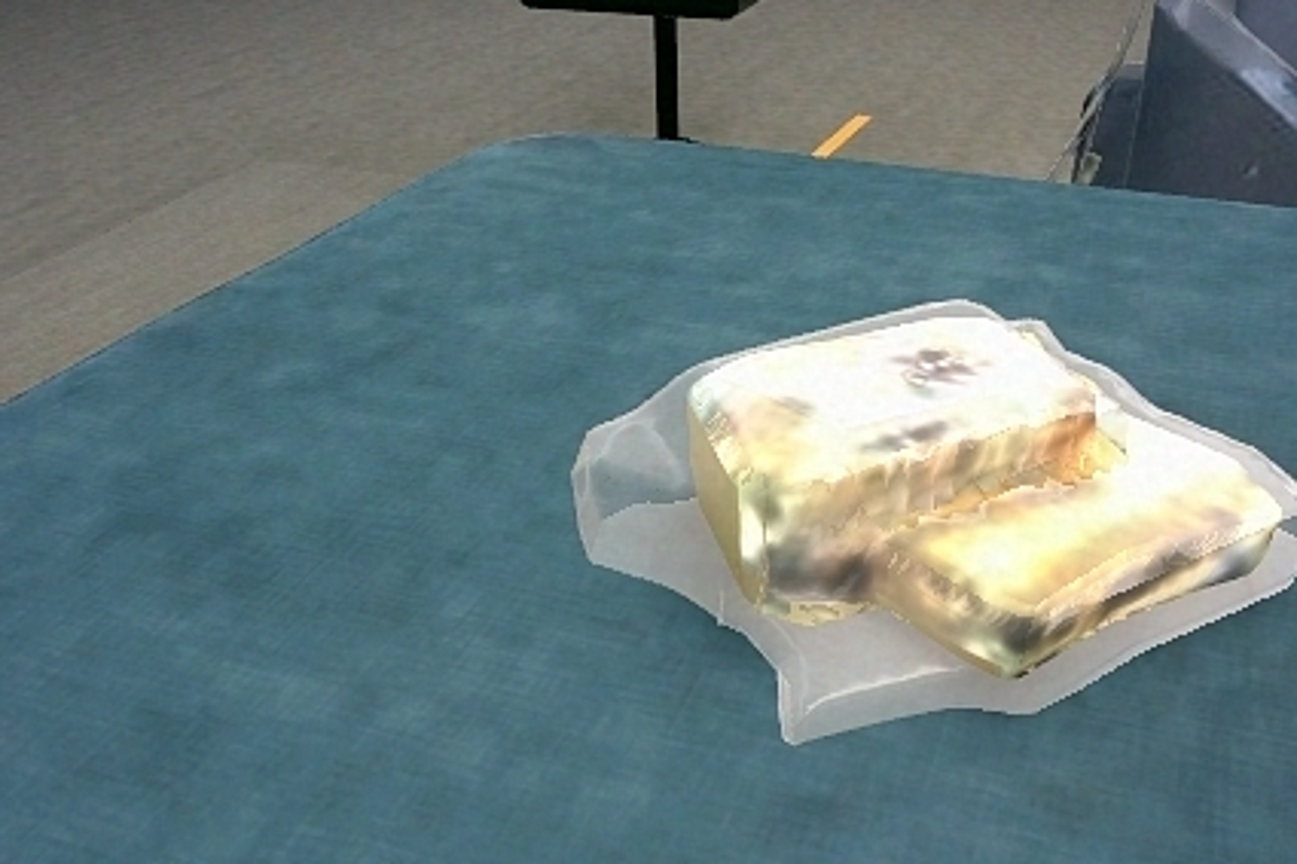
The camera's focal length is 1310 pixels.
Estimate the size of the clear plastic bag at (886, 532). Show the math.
Actual size ~ 12.9 cm
Edges: (668, 589), (1235, 441)
Apparent size = sqrt((1235 - 668)**2 + (589 - 441)**2) = 586 px
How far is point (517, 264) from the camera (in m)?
0.45
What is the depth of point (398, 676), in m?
0.26
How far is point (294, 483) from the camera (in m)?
0.32
